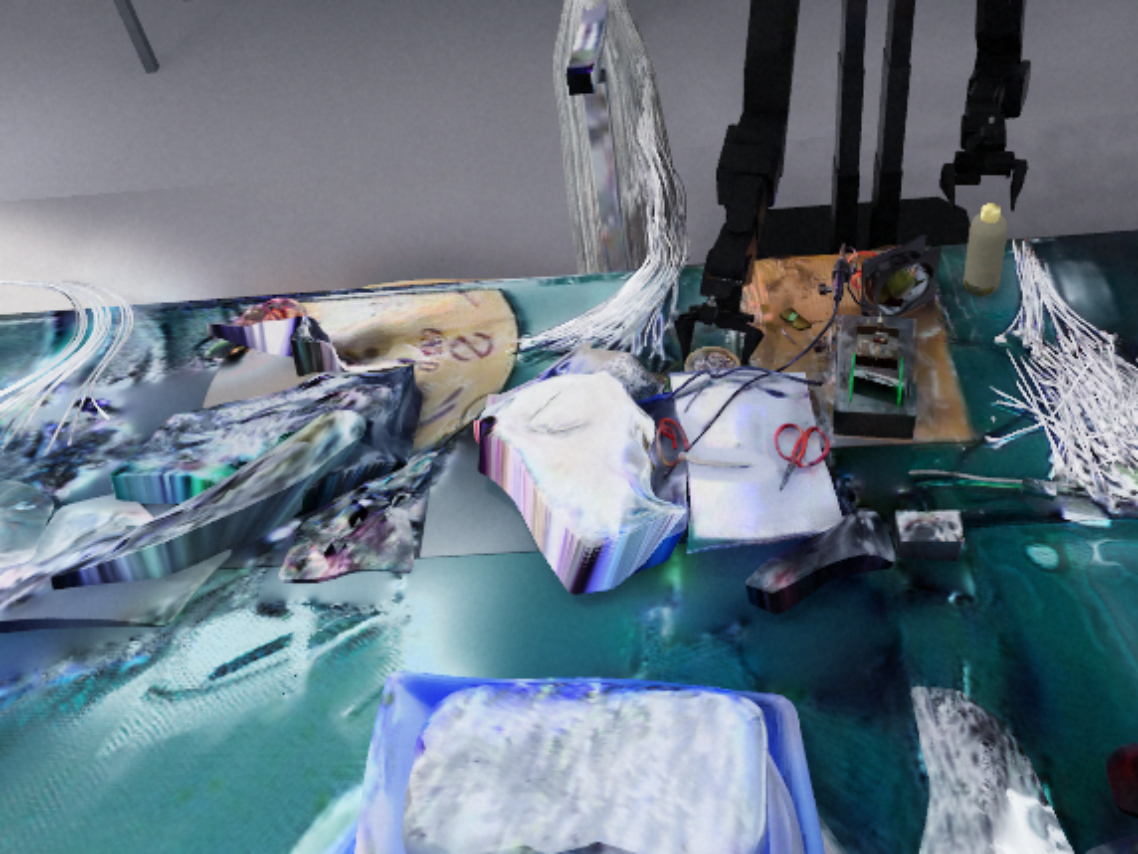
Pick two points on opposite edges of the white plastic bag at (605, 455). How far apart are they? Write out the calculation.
True size ≈ 25.2 cm
Edges: (523, 517), (654, 420)
Apparent size = √((654 - 523)² + (517 - 420)²) = 163 px
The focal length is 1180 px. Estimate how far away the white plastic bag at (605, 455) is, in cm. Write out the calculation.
Depth = focal length · true size / apparent size = 1180 · 25.2 / 163 = 182.4 cm
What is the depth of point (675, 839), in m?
1.317
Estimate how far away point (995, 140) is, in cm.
210.6
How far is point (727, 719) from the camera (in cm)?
141.1
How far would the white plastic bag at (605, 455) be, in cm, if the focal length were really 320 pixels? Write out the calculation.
Depth = focal length · true size / apparent size = 320 · 25.2 / 163 = 49.5 cm
